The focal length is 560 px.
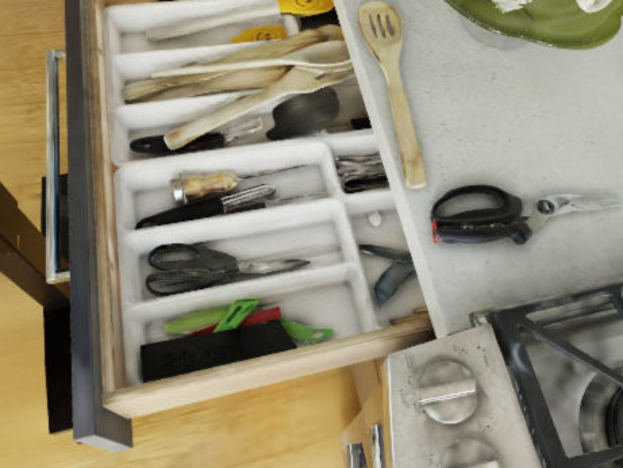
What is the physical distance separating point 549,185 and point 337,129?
0.34 m

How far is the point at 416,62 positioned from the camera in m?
0.71

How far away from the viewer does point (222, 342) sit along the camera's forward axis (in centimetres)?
69.5

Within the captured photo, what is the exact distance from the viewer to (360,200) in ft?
2.50

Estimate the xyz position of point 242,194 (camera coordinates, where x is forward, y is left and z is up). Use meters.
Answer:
(0.798, 0.091, 0.058)

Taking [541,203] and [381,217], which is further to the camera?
[381,217]

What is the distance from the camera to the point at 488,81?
0.70 meters

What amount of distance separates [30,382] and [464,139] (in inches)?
47.65

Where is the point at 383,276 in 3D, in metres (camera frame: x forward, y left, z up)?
(0.743, -0.098, -0.054)

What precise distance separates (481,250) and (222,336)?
1.056 ft

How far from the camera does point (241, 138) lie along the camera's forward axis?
2.739 feet

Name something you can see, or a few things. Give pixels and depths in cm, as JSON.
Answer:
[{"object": "wooden spoon", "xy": [325, 54], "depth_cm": 81.3}, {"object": "open drawer", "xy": [88, 257], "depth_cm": 63.4}]

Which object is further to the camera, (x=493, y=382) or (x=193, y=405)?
(x=193, y=405)

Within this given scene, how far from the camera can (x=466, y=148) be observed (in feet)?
2.15

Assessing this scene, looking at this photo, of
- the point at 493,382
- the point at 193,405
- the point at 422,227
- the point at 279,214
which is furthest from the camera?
the point at 193,405

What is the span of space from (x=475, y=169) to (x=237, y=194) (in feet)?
1.05

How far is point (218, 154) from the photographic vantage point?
770mm

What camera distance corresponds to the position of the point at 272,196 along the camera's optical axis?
798 mm
